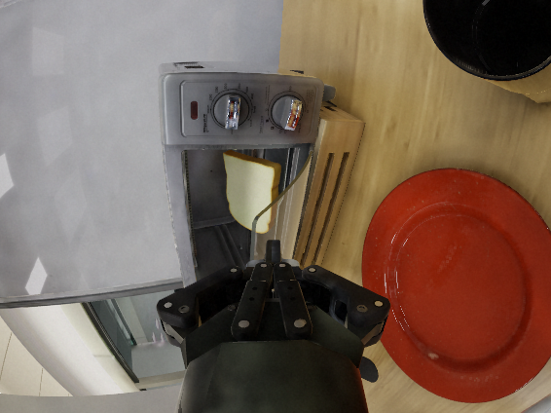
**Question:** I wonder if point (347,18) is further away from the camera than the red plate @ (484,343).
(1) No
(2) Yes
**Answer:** 2

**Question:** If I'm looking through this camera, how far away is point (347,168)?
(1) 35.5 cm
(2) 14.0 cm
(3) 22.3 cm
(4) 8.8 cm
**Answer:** 1

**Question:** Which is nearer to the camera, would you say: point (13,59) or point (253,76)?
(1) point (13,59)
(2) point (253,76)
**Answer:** 2

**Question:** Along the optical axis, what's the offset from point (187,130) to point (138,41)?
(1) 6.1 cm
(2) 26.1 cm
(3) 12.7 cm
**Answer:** 2

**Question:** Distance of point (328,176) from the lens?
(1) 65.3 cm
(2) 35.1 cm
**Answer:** 2

